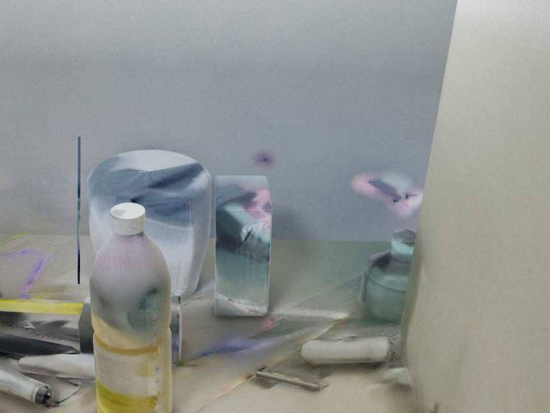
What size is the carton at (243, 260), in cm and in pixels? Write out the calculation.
True size ≈ 17.2 cm
Endpoints: (243, 175), (243, 316)
Apparent size = 316 − 175 = 141 px
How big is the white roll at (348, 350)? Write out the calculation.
True size ≈ 10.7 cm
Endpoints: (300, 354), (395, 347)
Apparent size = √((395 − 300)² + (354 − 347)²) = 95 px
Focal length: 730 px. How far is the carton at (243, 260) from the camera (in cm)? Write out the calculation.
Distance from the camera = focal length × true size ÷ apparent size = 730 × 17.2 ÷ 141 = 89.0 cm
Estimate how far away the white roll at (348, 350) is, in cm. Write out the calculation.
Distance from the camera = focal length × true size ÷ apparent size = 730 × 10.7 ÷ 95 = 82.2 cm
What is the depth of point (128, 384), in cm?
67.9
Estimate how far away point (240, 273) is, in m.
0.868
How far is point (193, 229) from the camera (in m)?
0.865
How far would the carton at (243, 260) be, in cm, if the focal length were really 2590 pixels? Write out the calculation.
Distance from the camera = focal length × true size ÷ apparent size = 2590 × 17.2 ÷ 141 = 315.9 cm
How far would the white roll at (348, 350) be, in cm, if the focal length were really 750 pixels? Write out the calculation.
Distance from the camera = focal length × true size ÷ apparent size = 750 × 10.7 ÷ 95 = 84.5 cm
